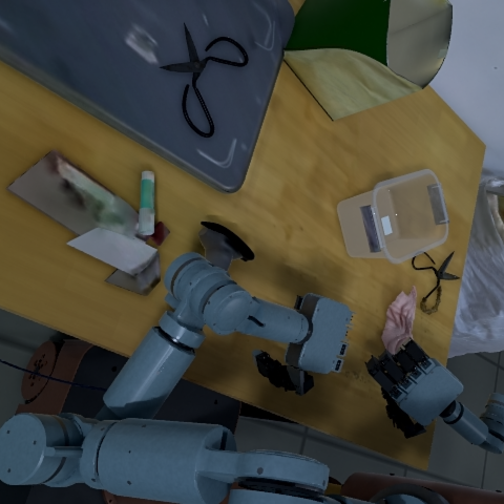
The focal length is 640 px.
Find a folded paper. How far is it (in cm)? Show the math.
Pixel: (98, 244)
Opposite edges: (85, 233), (148, 264)
Size in pixels = sqrt((148 - 85)**2 + (264 - 233)**2) = 70 px
True size ~ 11.0 cm
Distance = focal length * true size / size in pixels = 640 * 11.0 / 70 = 100.6 cm
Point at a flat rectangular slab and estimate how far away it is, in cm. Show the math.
Pixel: (57, 198)
Opposite edges: (29, 168), (136, 240)
Size in pixels = sqrt((136 - 29)**2 + (240 - 168)**2) = 129 px
True size ~ 18.3 cm
Distance = focal length * true size / size in pixels = 640 * 18.3 / 129 = 90.8 cm
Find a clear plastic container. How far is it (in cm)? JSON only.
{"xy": [392, 230], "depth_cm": 147.3}
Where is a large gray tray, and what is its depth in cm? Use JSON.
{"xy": [68, 57], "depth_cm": 93.1}
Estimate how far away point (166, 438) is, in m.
0.659
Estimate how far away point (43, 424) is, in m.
0.683
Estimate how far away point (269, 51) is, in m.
1.220
